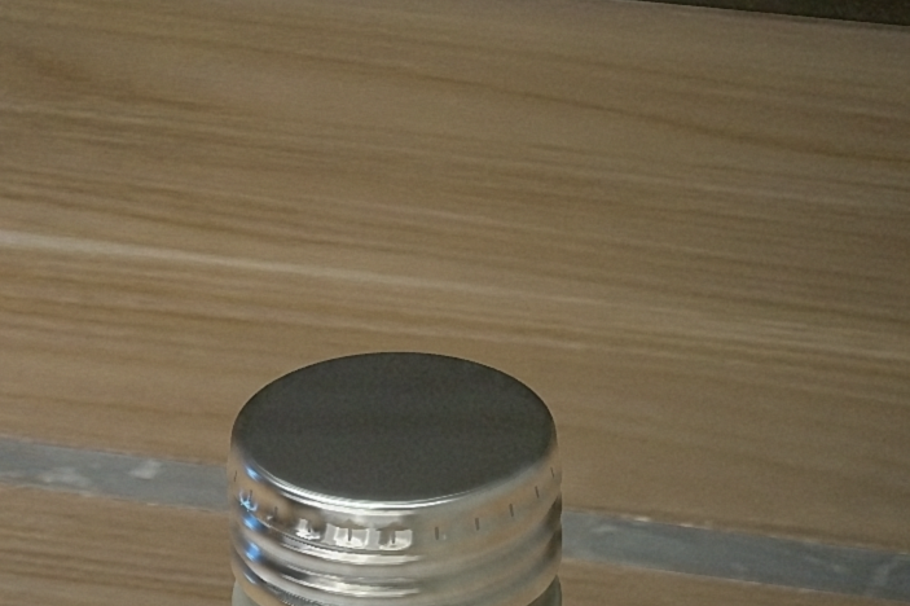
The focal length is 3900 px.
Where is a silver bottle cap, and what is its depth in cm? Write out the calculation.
Position in the image: (370, 483)
Edges: (228, 496), (561, 496)
Size in pixels = 561 - 228 = 333 px
Physical size ≈ 3.8 cm
Depth = focal length · physical size / size in pixels = 3900 · 3.8 / 333 = 44.5 cm
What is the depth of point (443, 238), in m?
0.900
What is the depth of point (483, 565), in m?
0.436
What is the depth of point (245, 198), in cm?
92.2
